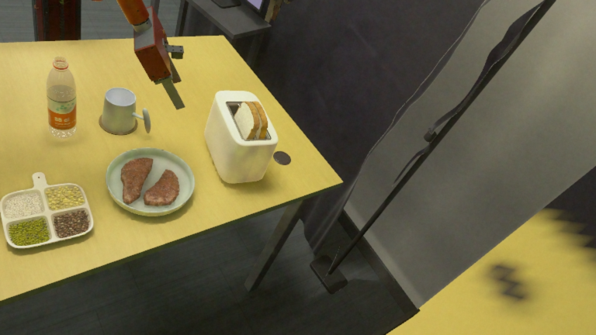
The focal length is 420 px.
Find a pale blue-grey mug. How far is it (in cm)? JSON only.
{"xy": [123, 108], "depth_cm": 108.8}
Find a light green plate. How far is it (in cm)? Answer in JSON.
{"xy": [173, 161], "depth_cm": 112.4}
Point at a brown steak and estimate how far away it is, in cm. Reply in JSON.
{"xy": [130, 192], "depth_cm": 100.7}
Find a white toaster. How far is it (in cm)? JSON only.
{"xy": [250, 158], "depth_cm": 109.4}
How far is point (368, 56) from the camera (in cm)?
159.3
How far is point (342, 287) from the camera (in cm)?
195.5
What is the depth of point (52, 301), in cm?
149.9
